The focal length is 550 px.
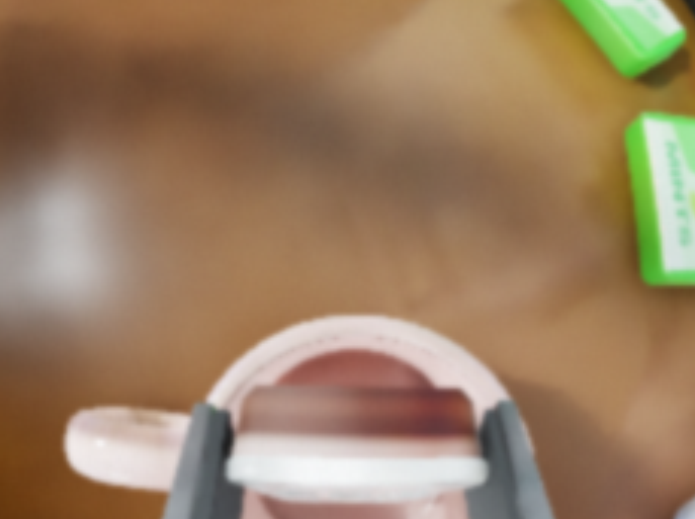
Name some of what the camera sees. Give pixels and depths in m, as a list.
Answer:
- remote control (356,423): 0.099 m

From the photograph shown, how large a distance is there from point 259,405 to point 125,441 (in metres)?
0.069

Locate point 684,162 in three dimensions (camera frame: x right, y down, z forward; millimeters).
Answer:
(163, -46, 231)

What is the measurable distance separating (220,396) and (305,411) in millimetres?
46

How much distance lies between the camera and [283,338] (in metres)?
0.141

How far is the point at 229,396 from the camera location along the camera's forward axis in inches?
5.45

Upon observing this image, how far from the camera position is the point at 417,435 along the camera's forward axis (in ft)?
0.323

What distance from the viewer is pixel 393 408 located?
0.101 metres

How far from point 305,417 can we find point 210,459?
0.019m

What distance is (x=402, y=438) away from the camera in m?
0.098

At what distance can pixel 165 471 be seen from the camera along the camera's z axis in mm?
146

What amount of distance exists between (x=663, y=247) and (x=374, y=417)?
18.8cm

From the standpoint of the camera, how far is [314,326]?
142 mm

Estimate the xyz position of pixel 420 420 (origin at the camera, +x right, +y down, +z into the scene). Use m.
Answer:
(0.014, 0.030, 0.100)

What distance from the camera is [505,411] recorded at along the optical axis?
105mm
